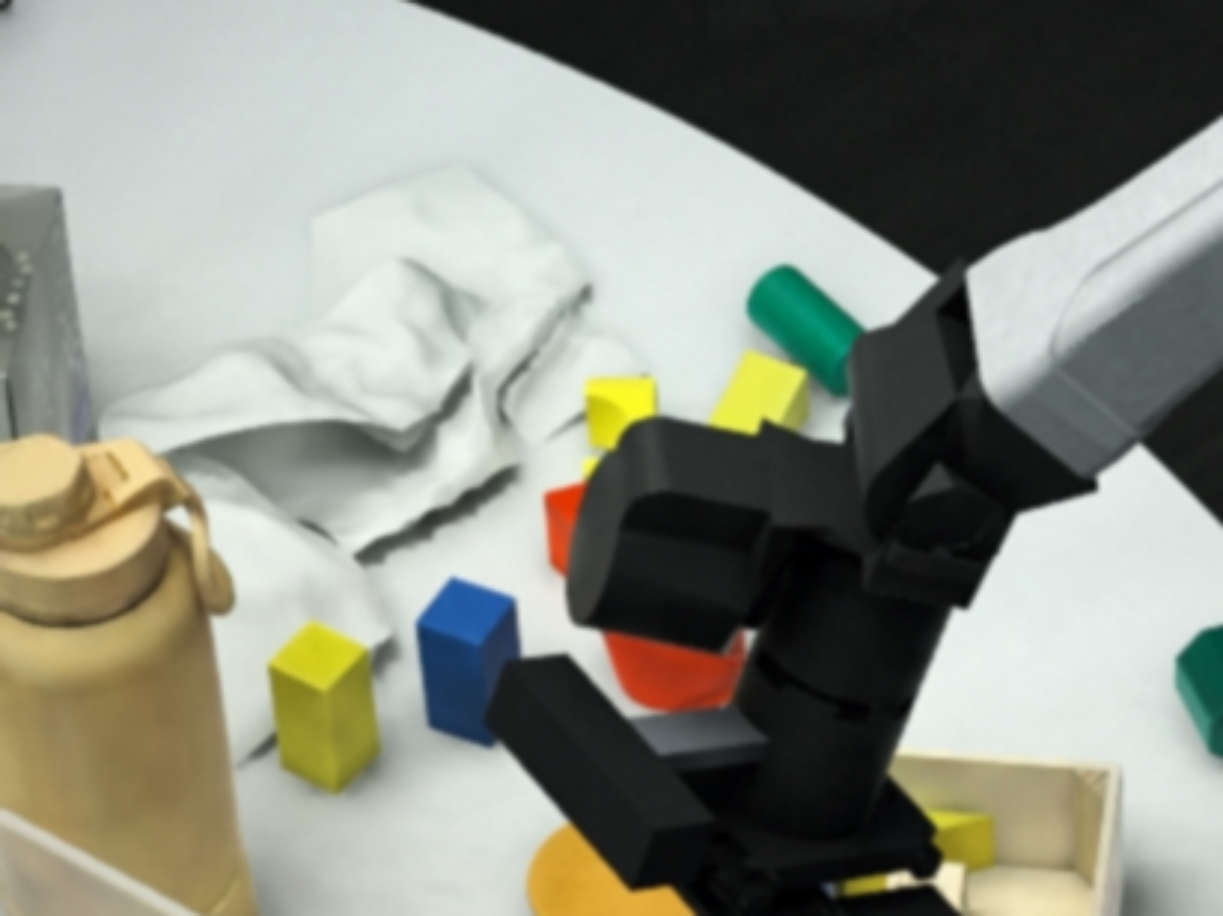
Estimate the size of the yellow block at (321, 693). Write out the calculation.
Actual size ~ 7.0 cm
Edge pixels: (313, 621), (334, 793)
Size in pixels = sqrt((334 - 313)**2 + (793 - 621)**2) = 173 px
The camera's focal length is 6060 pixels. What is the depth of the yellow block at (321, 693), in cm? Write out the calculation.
Distance from the camera = focal length * actual size / size in pixels = 6060 * 7.0 / 173 = 245.2 cm
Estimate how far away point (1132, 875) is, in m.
2.367
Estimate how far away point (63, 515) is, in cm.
214.6
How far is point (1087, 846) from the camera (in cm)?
234.3
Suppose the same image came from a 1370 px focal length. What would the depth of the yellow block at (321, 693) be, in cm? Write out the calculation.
Distance from the camera = focal length * actual size / size in pixels = 1370 * 7.0 / 173 = 55.4 cm
